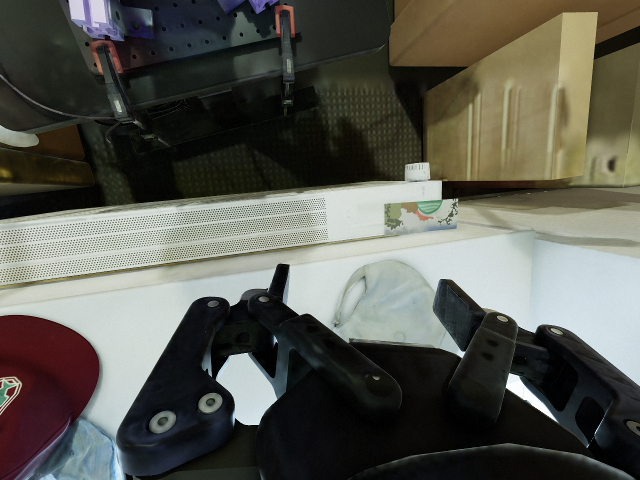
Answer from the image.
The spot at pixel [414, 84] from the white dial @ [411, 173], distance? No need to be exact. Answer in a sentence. Taking depth into account, the spot at pixel [414, 84] and the white dial @ [411, 173] are 79 cm apart.
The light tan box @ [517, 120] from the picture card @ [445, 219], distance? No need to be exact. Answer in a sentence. Taking depth into account, the light tan box @ [517, 120] and the picture card @ [445, 219] are 42 cm apart.
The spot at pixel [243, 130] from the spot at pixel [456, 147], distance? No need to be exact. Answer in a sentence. Taking depth into account, the spot at pixel [243, 130] and the spot at pixel [456, 147] are 86 cm apart.
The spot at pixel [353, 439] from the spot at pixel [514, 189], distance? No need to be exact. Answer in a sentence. Taking depth into account, the spot at pixel [353, 439] and the spot at pixel [514, 189] are 174 cm apart.
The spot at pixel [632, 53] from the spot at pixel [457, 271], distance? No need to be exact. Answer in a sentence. Taking depth into account, the spot at pixel [632, 53] and the spot at pixel [457, 271] are 69 cm apart.
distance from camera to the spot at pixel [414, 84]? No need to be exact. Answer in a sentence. The spot at pixel [414, 84] is at a depth of 123 cm.
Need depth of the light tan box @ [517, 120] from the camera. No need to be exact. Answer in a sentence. The depth at the light tan box @ [517, 120] is 81 cm.
